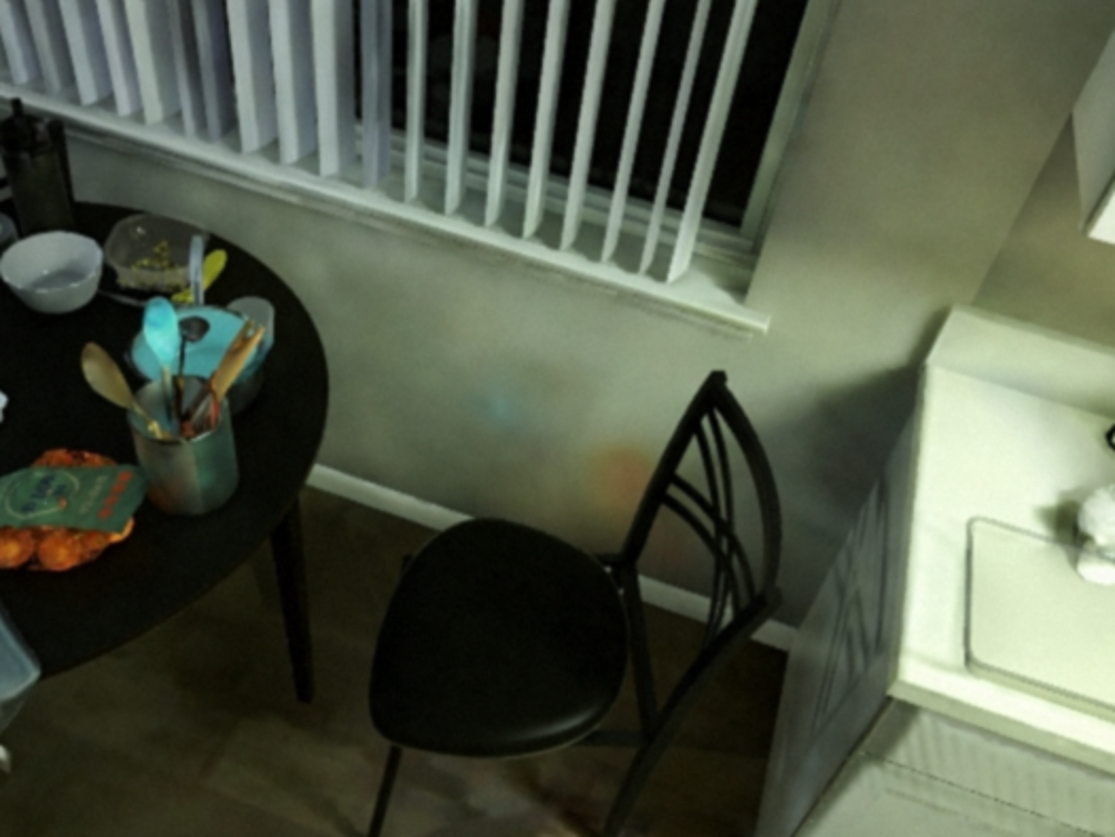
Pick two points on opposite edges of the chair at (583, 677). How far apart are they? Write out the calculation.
True size ~ 53.6 cm
Endpoints: (488, 517), (646, 783)
Size in pixels = sqrt((646 - 488)**2 + (783 - 517)**2) = 309 px
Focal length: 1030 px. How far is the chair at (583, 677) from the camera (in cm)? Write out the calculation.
Depth = focal length * true size / size in pixels = 1030 * 53.6 / 309 = 178.7 cm
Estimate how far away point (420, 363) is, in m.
2.11
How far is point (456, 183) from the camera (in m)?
1.81
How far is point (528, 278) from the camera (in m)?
1.87
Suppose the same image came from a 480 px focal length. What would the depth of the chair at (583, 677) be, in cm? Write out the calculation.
Depth = focal length * true size / size in pixels = 480 * 53.6 / 309 = 83.3 cm
